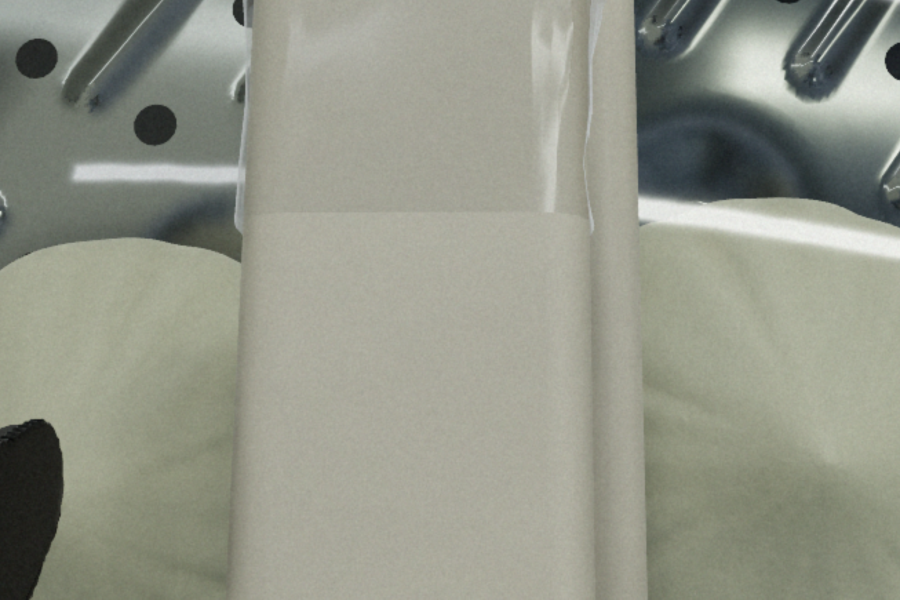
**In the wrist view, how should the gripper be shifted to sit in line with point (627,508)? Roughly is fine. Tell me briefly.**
1 cm right and 1 cm down, roughly.

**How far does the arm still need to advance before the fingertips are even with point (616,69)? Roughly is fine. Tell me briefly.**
3 cm in the pointing direction.

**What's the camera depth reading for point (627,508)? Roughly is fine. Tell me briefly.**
Looks like 12 cm.

